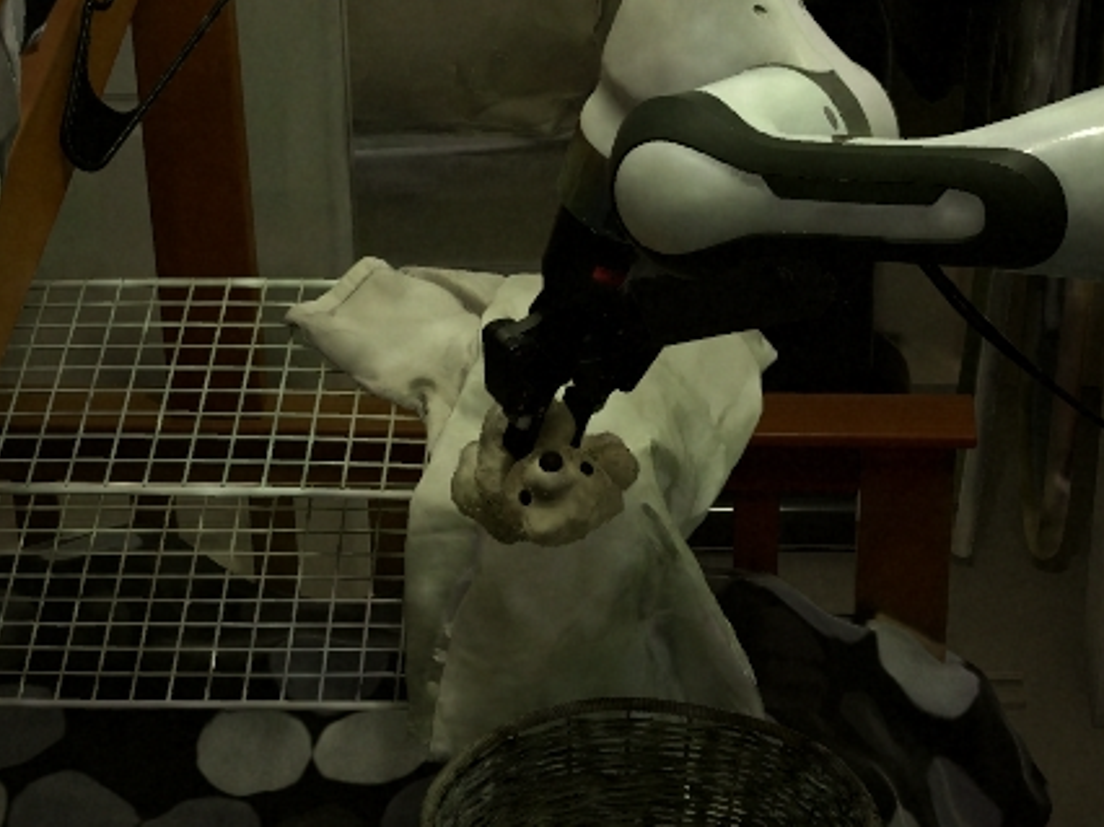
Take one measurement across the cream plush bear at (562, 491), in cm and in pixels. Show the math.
Real size ≈ 9.9 cm
Opposite edges: (479, 440), (610, 521)
Size in the image = √((610 - 479)² + (521 - 440)²) = 154 px
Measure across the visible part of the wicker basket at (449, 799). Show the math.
Real size ≈ 24.5 cm
Opposite edges: (448, 762), (842, 762)
Size in the image = 842 - 448 = 394 px
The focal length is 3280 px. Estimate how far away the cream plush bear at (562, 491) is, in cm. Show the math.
Depth = focal length × real size / size in the image = 3280 × 9.9 / 154 = 210.9 cm
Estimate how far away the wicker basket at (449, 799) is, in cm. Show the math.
Depth = focal length × real size / size in the image = 3280 × 24.5 / 394 = 204.0 cm
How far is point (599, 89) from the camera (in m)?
1.86
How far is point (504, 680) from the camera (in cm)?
216.7
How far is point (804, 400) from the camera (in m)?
2.64
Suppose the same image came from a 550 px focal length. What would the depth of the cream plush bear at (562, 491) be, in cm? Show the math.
Depth = focal length × real size / size in the image = 550 × 9.9 / 154 = 35.4 cm
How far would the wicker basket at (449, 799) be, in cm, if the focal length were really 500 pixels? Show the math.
Depth = focal length × real size / size in the image = 500 × 24.5 / 394 = 31.1 cm
